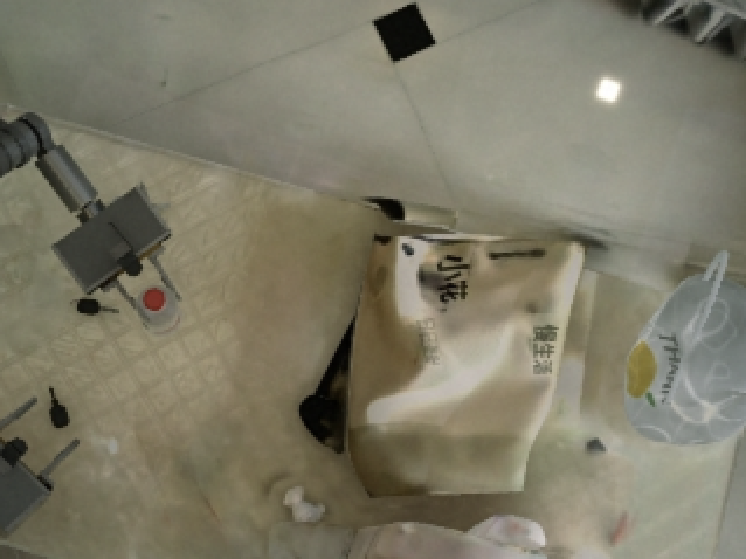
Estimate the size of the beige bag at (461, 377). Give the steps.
Physical span: about 41.5 cm
Endpoints: (451, 493), (475, 234)
Span in pixels = sqrt((475 - 451)^2 + (493 - 234)^2) = 260 px
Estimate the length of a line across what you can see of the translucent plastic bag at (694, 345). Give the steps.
Physical span: about 26.0 cm
Endpoints: (686, 443), (700, 274)
Span in pixels = sqrt((700 - 686)^2 + (443 - 274)^2) = 170 px
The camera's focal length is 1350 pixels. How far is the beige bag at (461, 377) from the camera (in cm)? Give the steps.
Distance from the camera = focal length * physical span / span in pixels = 1350 * 41.5 / 260 = 215.5 cm
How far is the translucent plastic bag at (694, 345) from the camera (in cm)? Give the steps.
Distance from the camera = focal length * physical span / span in pixels = 1350 * 26.0 / 170 = 206.5 cm
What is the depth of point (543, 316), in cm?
209.4
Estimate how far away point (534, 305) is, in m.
2.098
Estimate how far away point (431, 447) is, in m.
2.003
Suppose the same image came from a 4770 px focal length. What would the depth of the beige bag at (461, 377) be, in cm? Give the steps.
Distance from the camera = focal length * physical span / span in pixels = 4770 * 41.5 / 260 = 761.4 cm
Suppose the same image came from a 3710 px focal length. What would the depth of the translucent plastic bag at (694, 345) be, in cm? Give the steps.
Distance from the camera = focal length * physical span / span in pixels = 3710 * 26.0 / 170 = 567.4 cm
